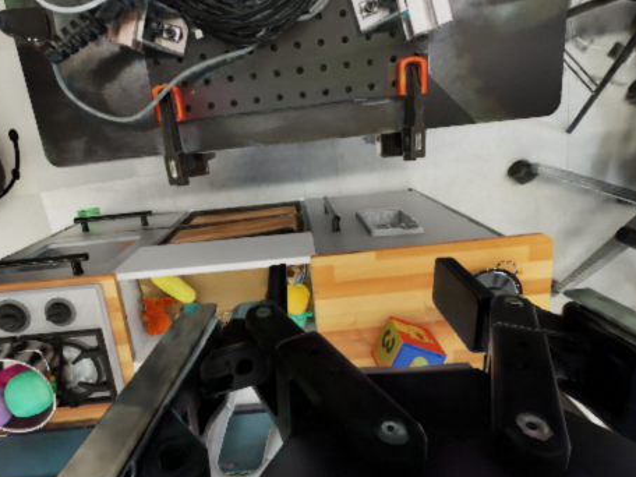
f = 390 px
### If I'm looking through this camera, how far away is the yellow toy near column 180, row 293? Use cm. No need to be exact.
69 centimeters

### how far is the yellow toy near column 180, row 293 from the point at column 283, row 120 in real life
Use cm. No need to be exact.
40 centimeters

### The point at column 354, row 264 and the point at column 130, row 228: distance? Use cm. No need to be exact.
66 centimeters

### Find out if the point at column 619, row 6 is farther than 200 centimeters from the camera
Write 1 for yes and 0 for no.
0

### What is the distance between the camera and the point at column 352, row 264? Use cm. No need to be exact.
64 centimeters

